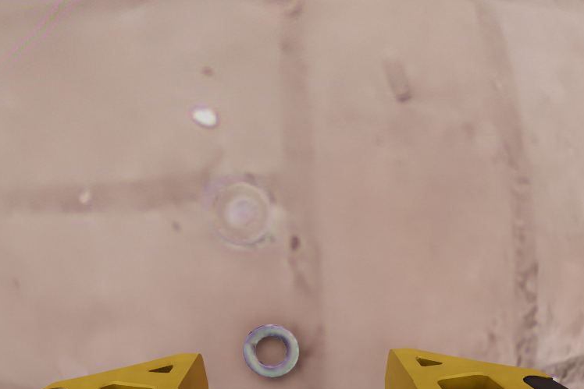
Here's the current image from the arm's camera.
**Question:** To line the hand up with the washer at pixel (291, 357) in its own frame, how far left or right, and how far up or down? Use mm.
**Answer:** left 2 and down 44

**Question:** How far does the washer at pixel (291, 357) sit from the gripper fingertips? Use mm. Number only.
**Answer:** 66

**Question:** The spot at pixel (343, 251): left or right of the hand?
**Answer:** right

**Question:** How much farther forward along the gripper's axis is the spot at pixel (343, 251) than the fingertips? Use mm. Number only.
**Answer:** 72

